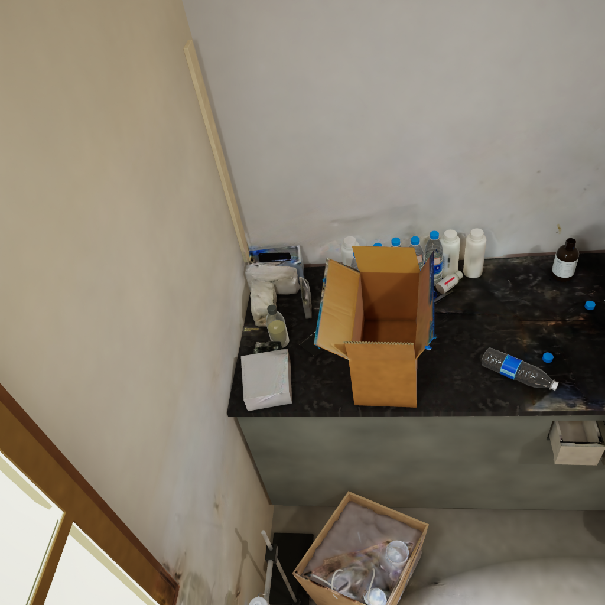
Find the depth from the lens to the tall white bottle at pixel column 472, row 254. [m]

1.96

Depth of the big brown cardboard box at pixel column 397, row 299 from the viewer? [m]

1.88

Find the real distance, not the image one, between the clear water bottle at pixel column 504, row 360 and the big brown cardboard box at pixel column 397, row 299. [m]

0.38

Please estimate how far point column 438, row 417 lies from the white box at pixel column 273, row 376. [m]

0.52

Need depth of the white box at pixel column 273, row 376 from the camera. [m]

1.78

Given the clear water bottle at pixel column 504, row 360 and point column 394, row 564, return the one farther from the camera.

point column 394, row 564

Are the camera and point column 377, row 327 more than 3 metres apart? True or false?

False.

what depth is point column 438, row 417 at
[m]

1.76

